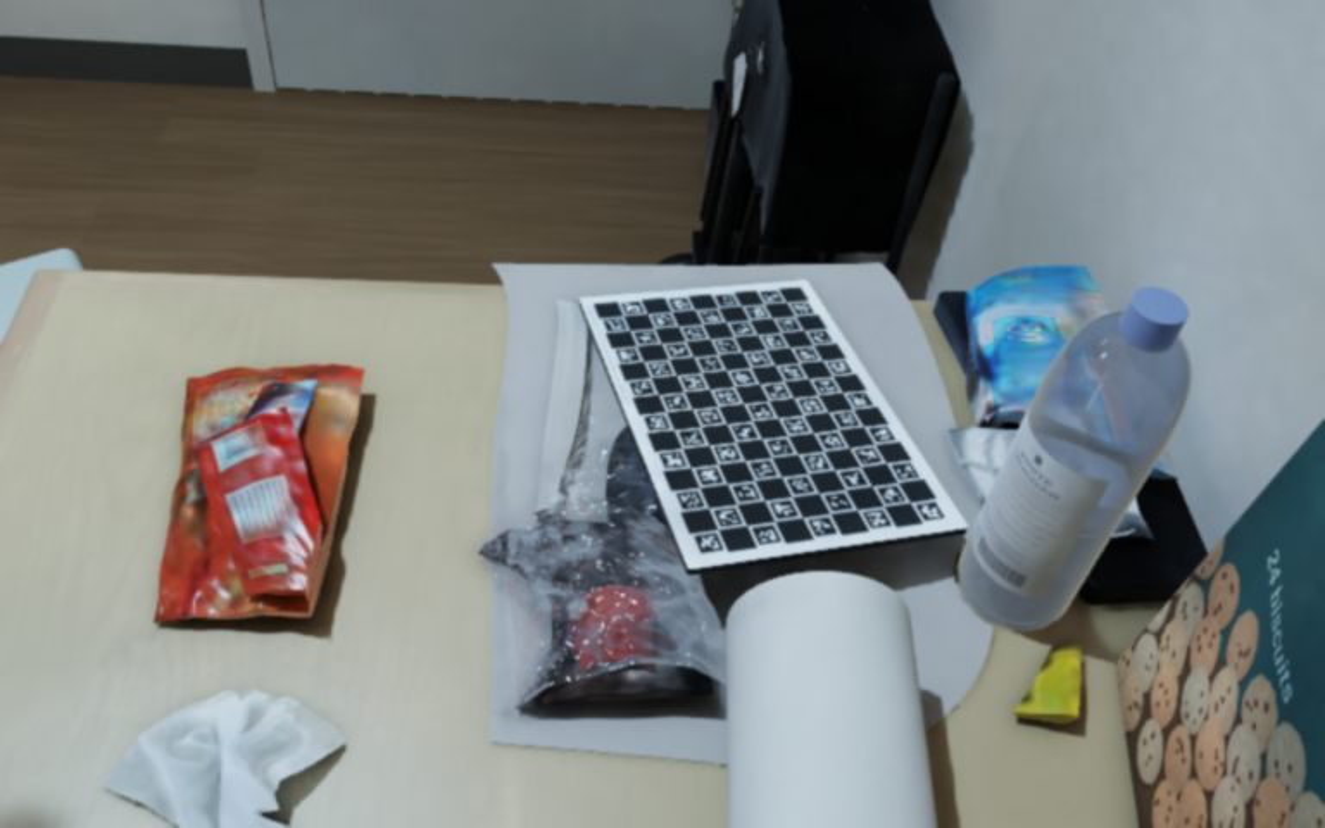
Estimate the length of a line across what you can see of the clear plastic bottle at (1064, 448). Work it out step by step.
Physical span ≈ 7.7 cm
Edges: (1019, 426), (1141, 487)
Span in pixels = √((1141 - 1019)² + (487 - 426)²) = 136 px
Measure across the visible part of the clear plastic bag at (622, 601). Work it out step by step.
Physical span ≈ 12.7 cm
Edges: (510, 611), (705, 594)
Span in pixels = √((705 - 510)² + (611 - 594)²) = 196 px
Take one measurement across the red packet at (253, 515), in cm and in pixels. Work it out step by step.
Physical span ≈ 6.4 cm
Edges: (219, 527), (313, 496)
Span in pixels = √((313 - 219)² + (527 - 496)²) = 99 px
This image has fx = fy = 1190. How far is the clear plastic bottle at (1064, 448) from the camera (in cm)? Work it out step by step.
Distance from the camera = focal length · physical span / span in pixels = 1190 · 7.7 / 136 = 67.4 cm
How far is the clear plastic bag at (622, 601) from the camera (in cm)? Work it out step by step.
Distance from the camera = focal length · physical span / span in pixels = 1190 · 12.7 / 196 = 77.1 cm
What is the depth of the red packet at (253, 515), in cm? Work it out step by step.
Distance from the camera = focal length · physical span / span in pixels = 1190 · 6.4 / 99 = 76.9 cm
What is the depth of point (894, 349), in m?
0.97
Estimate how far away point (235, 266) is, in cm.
207.1
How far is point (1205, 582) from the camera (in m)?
0.70
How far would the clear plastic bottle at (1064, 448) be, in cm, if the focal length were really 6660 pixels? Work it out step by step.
Distance from the camera = focal length · physical span / span in pixels = 6660 · 7.7 / 136 = 377.1 cm
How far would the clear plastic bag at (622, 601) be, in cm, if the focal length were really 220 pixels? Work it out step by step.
Distance from the camera = focal length · physical span / span in pixels = 220 · 12.7 / 196 = 14.3 cm
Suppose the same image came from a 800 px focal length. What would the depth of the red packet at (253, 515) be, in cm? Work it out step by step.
Distance from the camera = focal length · physical span / span in pixels = 800 · 6.4 / 99 = 51.7 cm
